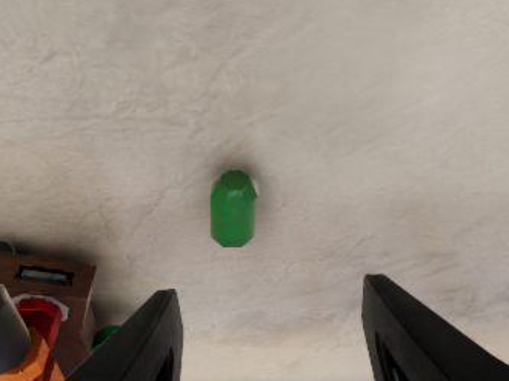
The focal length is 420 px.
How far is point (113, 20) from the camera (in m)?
0.117
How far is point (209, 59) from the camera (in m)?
0.126
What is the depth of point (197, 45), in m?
0.123
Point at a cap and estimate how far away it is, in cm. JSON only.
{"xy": [243, 198], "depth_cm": 14.4}
